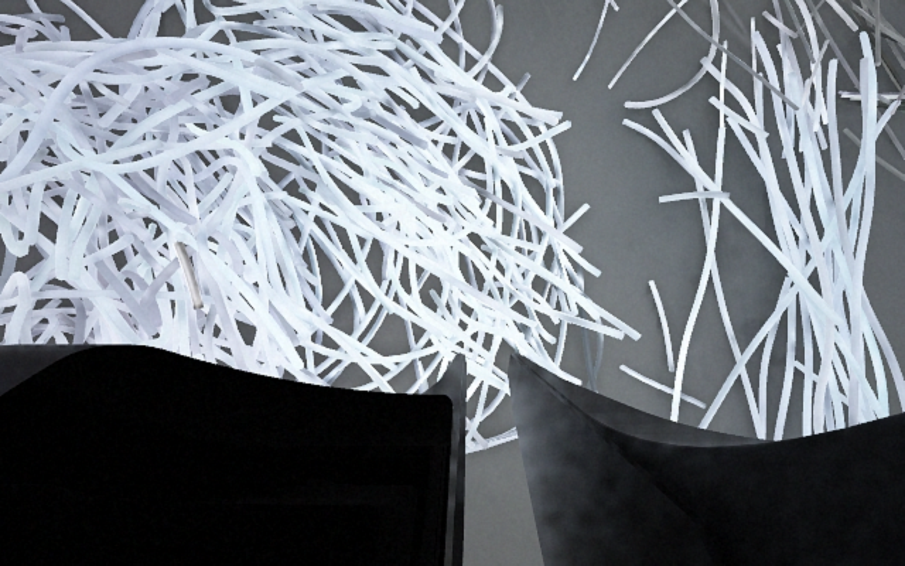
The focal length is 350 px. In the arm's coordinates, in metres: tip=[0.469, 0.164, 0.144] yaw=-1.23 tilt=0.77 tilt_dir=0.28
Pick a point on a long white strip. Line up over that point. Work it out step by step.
Long white strip: at (871, 74)
Where the gripper would land: (465, 338)
Error right in the picture ≈ 0.310 m
Error up in the picture ≈ 0.193 m
Picture right, in the arm's axes = (cos(yaw), sin(yaw)) = (cos(-1.23), sin(-1.23)) = (0.334, -0.942)
Picture up, in the arm's axes = (-sin(yaw), cos(yaw)) = (0.942, 0.334)
Move = error right * picture right + error up * picture up = 0.310 * (0.334, -0.942) + 0.193 * (0.942, 0.334) = (0.285, -0.228) m
New position = tip + move = (0.469, 0.164) + (0.285, -0.228) = (0.754, -0.064) m
Distance to move = sqrt(0.285^2 + (-0.228)^2) = 0.365 m
Already lined up (within 0.02 m)? 0.365 >= 0.02, so no
